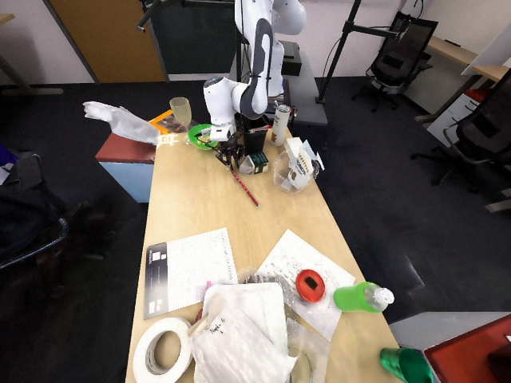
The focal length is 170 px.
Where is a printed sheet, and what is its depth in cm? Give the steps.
Position in the image: (195, 262)
Edges: (177, 240), (192, 304)
Size in pixels = sqrt((192 - 177)^2 + (304 - 240)^2) = 66 px
True size ≈ 21.2 cm
Distance from the camera = focal length * true size / size in pixels = 170 * 21.2 / 66 = 54.6 cm
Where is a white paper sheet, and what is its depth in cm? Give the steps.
Position in the image: (293, 254)
Edges: (295, 303), (328, 258)
Size in pixels = sqrt((328 - 295)^2 + (303 - 258)^2) = 56 px
True size ≈ 19.3 cm
Distance from the camera = focal length * true size / size in pixels = 170 * 19.3 / 56 = 58.6 cm
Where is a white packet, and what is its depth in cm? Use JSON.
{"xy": [237, 340], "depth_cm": 40.9}
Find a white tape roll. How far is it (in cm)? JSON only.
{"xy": [141, 362], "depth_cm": 41.4}
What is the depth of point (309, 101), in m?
1.183
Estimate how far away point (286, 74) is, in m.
1.382
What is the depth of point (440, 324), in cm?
89.1
